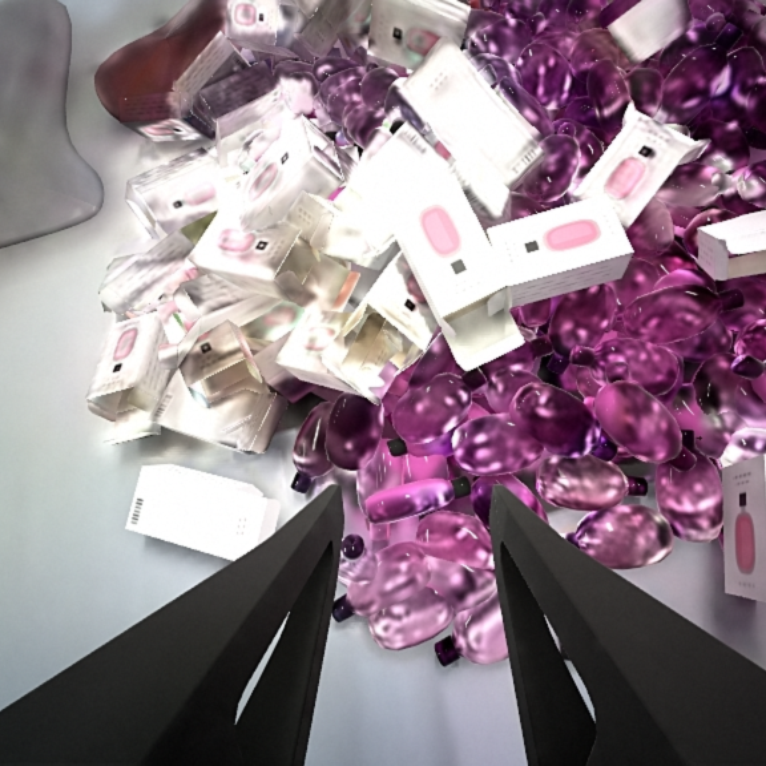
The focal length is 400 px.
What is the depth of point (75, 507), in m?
0.341
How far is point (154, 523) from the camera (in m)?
0.297
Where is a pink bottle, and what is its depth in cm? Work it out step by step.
Location: (605, 480)
Edge pixels: (536, 483), (629, 483)
Size in the image = 629 − 536 = 93 px
True size ≈ 6.3 cm
Depth = focal length × true size ÷ size in the image = 400 × 6.3 ÷ 93 = 27.1 cm
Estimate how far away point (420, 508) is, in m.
0.265
